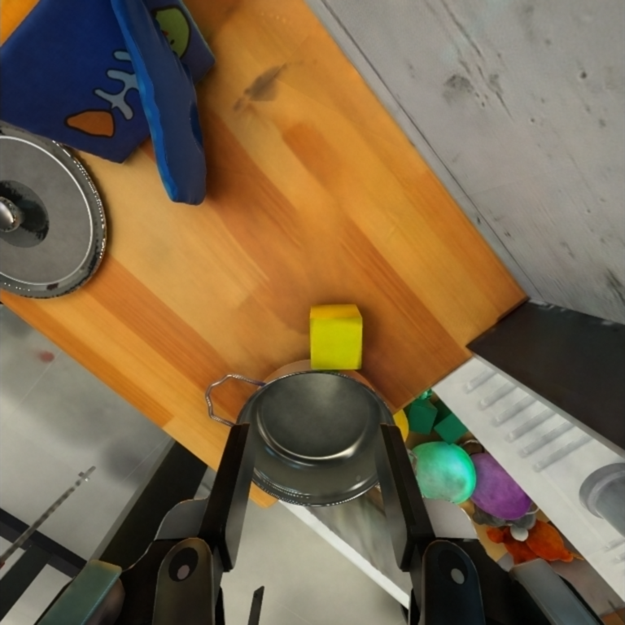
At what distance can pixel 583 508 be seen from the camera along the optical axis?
0.728 feet

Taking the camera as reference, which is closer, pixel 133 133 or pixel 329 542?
pixel 133 133

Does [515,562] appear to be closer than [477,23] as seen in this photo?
No

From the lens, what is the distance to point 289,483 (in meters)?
0.192

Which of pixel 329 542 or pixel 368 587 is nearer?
pixel 329 542

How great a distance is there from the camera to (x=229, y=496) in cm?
8.2

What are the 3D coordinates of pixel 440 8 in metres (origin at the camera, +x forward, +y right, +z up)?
(0.086, 0.039, 0.093)

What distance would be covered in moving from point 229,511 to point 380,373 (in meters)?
0.133

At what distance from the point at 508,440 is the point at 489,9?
0.781 ft

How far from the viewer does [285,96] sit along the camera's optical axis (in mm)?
148

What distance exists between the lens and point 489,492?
11.15 inches

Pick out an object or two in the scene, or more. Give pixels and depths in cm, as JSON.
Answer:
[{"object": "yellow block", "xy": [329, 326], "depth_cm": 15.1}]

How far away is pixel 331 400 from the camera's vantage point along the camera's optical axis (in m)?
0.196

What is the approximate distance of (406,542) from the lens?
0.075m

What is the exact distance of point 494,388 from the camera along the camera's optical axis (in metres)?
0.194

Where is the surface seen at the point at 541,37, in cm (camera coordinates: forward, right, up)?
(7.1, 5.8, 6.9)

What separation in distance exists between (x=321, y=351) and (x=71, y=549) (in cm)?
152.9

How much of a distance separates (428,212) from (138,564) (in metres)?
0.188
